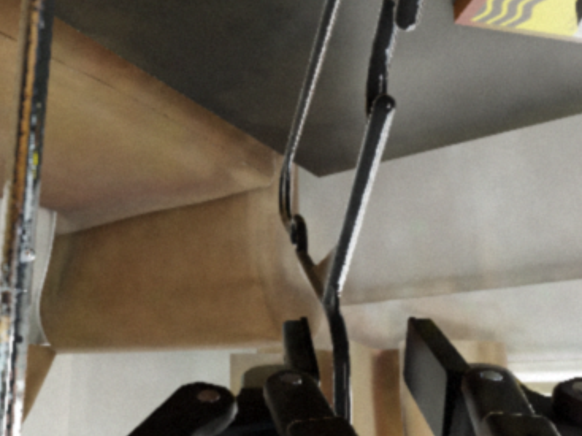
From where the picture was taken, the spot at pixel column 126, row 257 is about one hundred nineteen centimetres away.
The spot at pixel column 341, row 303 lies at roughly one hundred thirty-five centimetres from the camera.
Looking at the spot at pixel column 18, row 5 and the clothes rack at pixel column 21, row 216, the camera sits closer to the clothes rack at pixel column 21, row 216.
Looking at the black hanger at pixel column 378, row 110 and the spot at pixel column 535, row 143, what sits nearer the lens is the black hanger at pixel column 378, row 110.
